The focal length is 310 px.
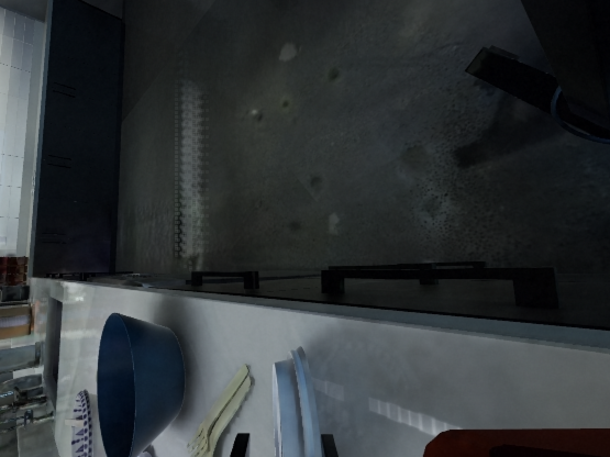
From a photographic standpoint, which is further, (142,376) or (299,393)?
(142,376)

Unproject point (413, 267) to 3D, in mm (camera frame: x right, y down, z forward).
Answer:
(182, 66, 533)

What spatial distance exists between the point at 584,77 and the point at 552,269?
436 mm

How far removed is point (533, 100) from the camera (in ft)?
2.46

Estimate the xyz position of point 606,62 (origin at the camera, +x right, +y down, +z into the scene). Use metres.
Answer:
(0.388, -0.216, 0.422)

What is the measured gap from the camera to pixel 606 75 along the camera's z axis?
0.45 meters

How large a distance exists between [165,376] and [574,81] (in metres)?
0.74

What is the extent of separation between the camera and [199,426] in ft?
1.08

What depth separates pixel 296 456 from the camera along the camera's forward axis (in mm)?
154

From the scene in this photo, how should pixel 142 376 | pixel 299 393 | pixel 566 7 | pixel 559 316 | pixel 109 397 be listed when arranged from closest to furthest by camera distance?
pixel 299 393 → pixel 559 316 → pixel 142 376 → pixel 566 7 → pixel 109 397

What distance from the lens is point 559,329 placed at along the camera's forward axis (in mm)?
158

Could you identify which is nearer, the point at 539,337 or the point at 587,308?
the point at 539,337

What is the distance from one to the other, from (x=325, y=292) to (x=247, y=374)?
0.13 meters

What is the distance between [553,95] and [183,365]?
0.92 m

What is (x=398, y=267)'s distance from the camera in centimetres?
55.2

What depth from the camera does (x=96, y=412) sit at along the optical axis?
0.50m

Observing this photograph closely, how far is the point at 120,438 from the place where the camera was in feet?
1.24
